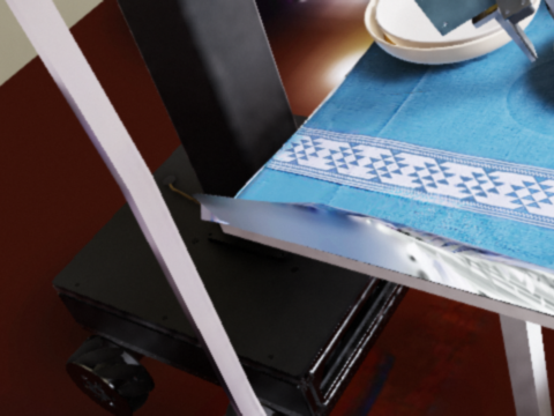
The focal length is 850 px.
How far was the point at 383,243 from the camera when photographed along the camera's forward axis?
74.0 cm

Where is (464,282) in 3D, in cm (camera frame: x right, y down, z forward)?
(15.7, 6.2, 71.1)

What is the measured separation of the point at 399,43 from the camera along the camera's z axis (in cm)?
96.6

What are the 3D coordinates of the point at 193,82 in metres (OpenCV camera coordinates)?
(-0.121, -0.181, 1.221)

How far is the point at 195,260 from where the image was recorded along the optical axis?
146.7 centimetres

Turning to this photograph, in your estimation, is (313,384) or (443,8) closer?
(443,8)

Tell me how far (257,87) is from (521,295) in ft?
2.24

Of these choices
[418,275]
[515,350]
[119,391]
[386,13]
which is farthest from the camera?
[119,391]

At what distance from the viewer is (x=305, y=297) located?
4.362ft

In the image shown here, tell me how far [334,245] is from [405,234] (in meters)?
0.09

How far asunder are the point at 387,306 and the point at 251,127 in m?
0.38

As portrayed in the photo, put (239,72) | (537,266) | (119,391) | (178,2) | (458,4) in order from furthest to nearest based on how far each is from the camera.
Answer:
(119,391) → (239,72) → (178,2) → (458,4) → (537,266)

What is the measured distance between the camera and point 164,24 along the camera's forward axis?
116.5 cm

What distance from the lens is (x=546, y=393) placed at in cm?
100.7

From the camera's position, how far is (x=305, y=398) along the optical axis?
1256mm

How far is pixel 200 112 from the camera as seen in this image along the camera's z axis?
1.26 m

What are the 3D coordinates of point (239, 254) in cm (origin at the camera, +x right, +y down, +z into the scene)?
(-6.4, 8.0, 144.6)

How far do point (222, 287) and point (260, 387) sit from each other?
18.2 centimetres

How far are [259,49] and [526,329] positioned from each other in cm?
58.8

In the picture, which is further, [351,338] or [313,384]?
[351,338]

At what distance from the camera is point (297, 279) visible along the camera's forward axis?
1364 mm

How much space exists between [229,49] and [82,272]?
21.79 inches
